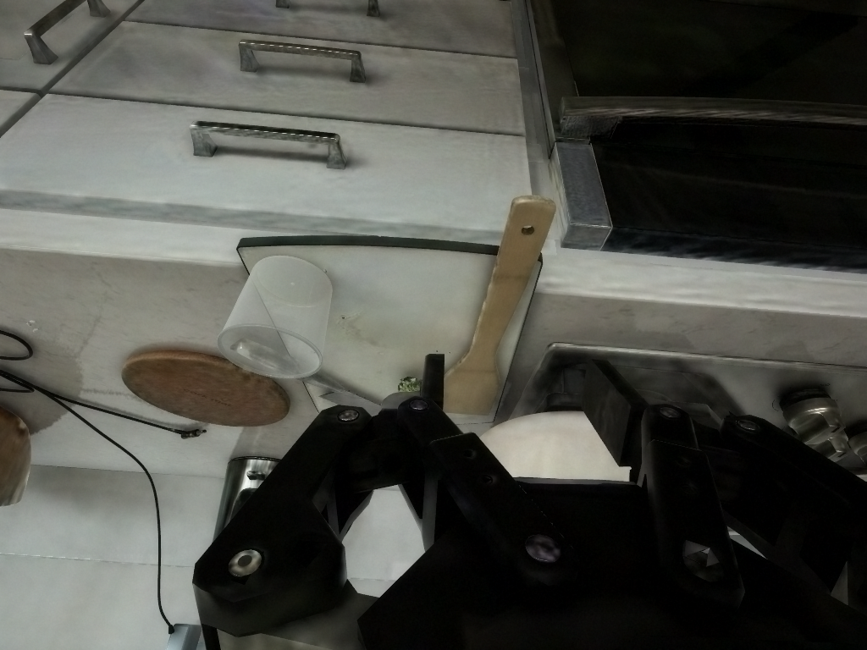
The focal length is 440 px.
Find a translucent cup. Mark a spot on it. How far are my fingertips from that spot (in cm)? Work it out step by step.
Where the fingertips would meet: pixel (513, 373), depth ≈ 17.3 cm
Translucent cup: pixel (284, 313), depth ≈ 28.0 cm
Ahead = object depth - fingertip depth = 28.0 - 17.3 = 10.7 cm
Right of the fingertips ≈ -12.6 cm
Down from the fingertips ≈ -2.6 cm
Straight-line distance = sqrt(ahead^2 + right^2 + down^2) = sqrt(10.7^2 + (-12.6)^2 + (-2.6)^2) = 16.7 cm
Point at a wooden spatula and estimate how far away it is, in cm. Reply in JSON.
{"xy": [475, 383], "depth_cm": 44.1}
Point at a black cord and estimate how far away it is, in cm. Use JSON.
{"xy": [191, 433], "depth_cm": 62.9}
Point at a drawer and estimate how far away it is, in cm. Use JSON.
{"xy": [180, 157], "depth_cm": 43.1}
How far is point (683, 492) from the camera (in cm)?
8.7
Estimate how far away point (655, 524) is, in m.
0.081
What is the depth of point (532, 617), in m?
0.068
